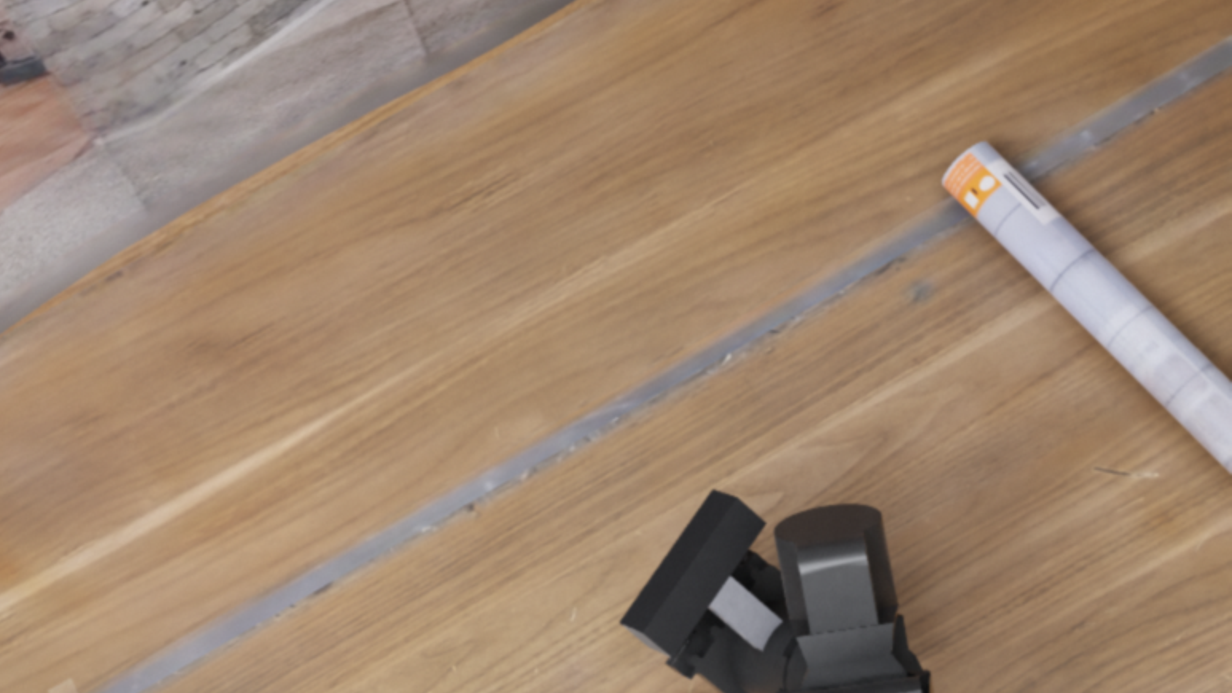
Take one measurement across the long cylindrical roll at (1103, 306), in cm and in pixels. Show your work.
Actual span ≈ 3.8 cm
Edges: (1083, 327), (1128, 282)
Span in pixels = √((1128 − 1083)² + (327 − 282)²) = 64 px
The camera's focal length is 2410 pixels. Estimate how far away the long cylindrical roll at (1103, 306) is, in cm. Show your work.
Depth = focal length × actual span / span in pixels = 2410 × 3.8 / 64 = 143.1 cm
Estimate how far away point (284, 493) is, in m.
1.598
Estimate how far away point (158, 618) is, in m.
1.591
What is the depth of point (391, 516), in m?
1.576
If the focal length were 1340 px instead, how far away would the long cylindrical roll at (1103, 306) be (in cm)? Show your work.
Depth = focal length × actual span / span in pixels = 1340 × 3.8 / 64 = 79.6 cm
